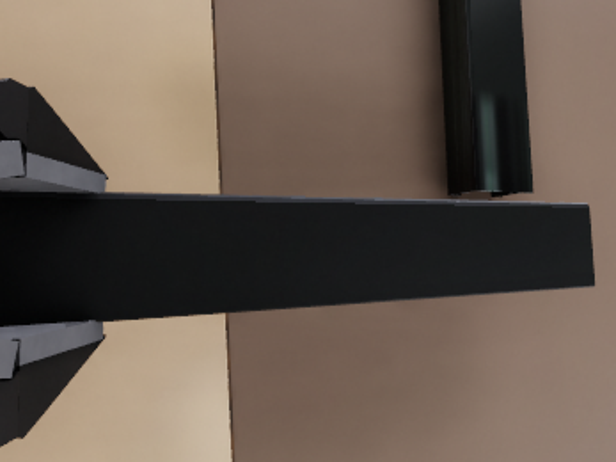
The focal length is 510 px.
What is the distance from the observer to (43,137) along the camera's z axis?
12.9 cm

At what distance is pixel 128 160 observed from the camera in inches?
8.28

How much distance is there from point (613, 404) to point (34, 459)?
0.306m

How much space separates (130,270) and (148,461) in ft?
0.312

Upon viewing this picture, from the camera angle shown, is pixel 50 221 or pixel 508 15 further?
pixel 508 15

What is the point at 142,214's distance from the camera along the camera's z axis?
157 mm

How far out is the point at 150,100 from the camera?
0.215 m

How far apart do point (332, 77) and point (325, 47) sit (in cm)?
1.5

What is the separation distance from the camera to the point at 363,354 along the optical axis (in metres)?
0.247

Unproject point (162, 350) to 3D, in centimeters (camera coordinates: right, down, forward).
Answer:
(-5.9, 4.8, 21.2)

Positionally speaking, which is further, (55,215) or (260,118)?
(260,118)

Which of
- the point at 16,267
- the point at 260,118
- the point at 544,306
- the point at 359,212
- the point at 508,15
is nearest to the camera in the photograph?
the point at 16,267

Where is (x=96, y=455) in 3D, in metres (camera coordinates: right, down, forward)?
(-0.080, 0.084, 0.202)

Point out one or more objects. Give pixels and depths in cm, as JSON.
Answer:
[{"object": "black profile", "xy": [71, 244], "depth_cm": 15.0}]

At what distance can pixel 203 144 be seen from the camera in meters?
0.222

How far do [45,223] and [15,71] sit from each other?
85 millimetres

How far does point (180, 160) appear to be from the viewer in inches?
8.60

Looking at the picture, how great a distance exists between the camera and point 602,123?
0.322 metres
